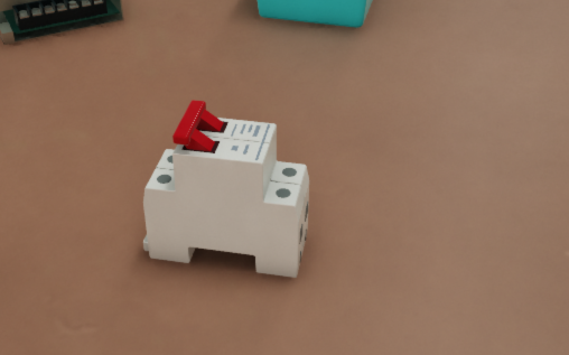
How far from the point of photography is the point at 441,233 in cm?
44.4

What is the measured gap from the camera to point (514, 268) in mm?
422

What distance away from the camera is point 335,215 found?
1.498ft

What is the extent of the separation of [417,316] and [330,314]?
4.3 cm

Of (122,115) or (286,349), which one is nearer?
(286,349)

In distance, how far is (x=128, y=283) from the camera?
0.41 metres

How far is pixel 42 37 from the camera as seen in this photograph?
0.64m

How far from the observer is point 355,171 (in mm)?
491

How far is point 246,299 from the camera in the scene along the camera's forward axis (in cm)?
40.2

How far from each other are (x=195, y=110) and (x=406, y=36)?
0.987 feet

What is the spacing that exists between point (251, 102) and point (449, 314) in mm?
230

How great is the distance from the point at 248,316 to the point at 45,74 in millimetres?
296

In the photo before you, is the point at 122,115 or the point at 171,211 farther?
the point at 122,115

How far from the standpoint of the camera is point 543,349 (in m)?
0.38

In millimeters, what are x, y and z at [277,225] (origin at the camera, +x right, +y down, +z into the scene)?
(-4, 24, 395)

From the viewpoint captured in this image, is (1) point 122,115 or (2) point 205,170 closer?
(2) point 205,170

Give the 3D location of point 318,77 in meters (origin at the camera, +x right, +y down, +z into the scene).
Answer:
(0.026, -0.075, 0.587)

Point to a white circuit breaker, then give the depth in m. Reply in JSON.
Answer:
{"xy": [214, 194], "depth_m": 0.390}
